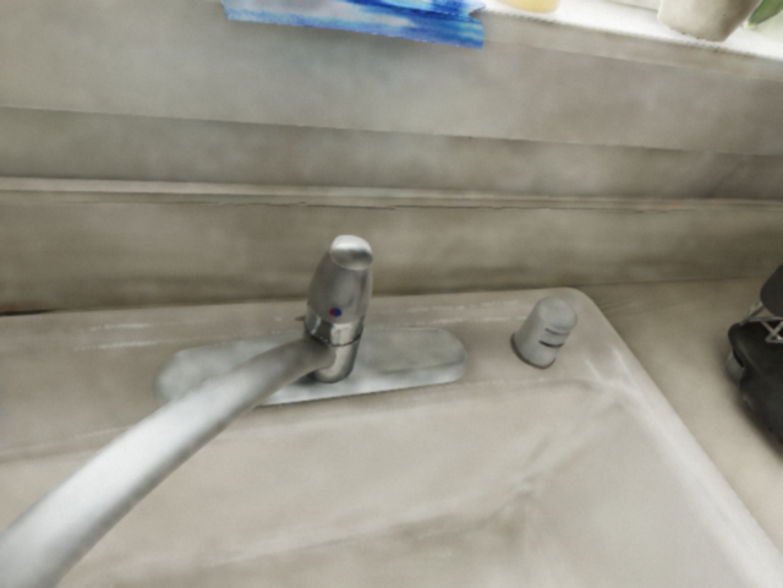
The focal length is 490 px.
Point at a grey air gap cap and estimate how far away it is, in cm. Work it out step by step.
Pixel: (536, 341)
Edges: (524, 362), (562, 300)
Apparent size = sqrt((562 - 524)^2 + (362 - 300)^2) = 73 px
Physical size ≈ 6.7 cm
Depth = focal length * physical size / apparent size = 490 * 6.7 / 73 = 45.0 cm
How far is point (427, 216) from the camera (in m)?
0.46
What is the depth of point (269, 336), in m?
0.42
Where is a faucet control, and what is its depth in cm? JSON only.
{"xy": [348, 262], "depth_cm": 22.6}
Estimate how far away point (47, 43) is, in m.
0.29
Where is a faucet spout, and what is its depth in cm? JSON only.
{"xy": [181, 424], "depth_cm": 20.4}
